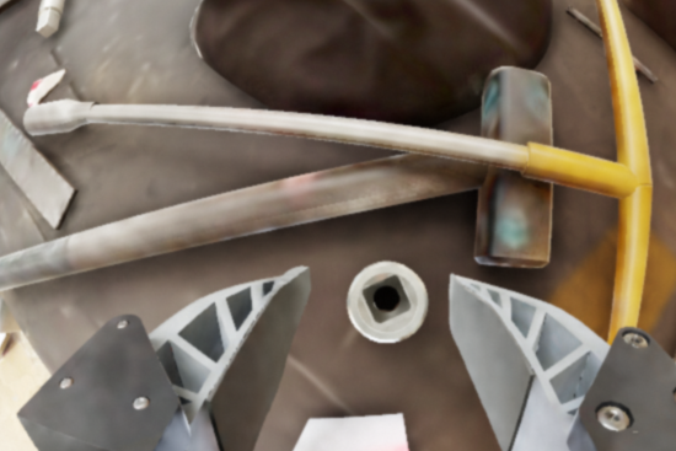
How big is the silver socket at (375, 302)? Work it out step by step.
True span ~ 2.3 cm
Edges: (346, 302), (427, 302)
Span in pixels = 427 - 346 = 81 px
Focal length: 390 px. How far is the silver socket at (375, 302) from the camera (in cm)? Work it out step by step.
Distance from the camera = focal length * true span / span in pixels = 390 * 2.3 / 81 = 11.1 cm
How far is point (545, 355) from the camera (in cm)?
8.3
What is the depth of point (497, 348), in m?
0.080
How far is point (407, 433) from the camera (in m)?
0.144
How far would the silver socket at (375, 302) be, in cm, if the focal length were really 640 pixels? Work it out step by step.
Distance from the camera = focal length * true span / span in pixels = 640 * 2.3 / 81 = 18.2 cm
